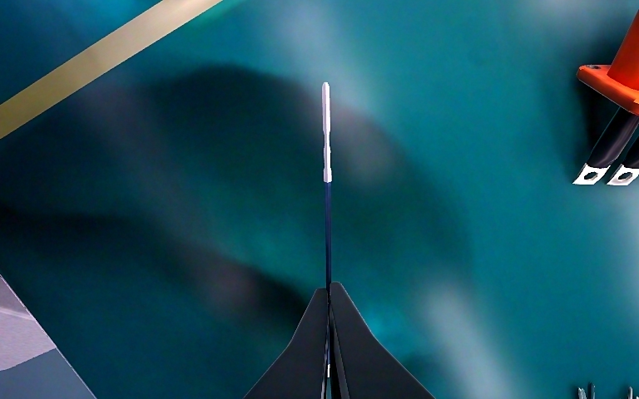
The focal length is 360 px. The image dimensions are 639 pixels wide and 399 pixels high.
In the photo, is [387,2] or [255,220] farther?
[255,220]

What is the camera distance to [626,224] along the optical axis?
150 mm

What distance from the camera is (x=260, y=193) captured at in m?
0.151

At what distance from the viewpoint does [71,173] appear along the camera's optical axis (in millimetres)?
151

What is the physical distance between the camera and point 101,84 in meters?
0.142

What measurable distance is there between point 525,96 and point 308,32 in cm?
8.6

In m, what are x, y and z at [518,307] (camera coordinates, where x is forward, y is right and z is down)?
(0.161, 0.088, 0.048)

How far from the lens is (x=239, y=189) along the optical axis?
15.1 centimetres

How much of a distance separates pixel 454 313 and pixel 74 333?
0.176m

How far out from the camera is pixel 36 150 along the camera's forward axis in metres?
0.149

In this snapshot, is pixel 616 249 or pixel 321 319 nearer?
pixel 321 319

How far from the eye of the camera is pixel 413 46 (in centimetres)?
13.5

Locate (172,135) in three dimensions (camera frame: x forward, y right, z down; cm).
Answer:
(14.6, -5.9, -2.6)

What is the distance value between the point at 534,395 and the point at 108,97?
0.753 feet

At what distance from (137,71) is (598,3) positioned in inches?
6.74

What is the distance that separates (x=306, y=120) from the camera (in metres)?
0.143
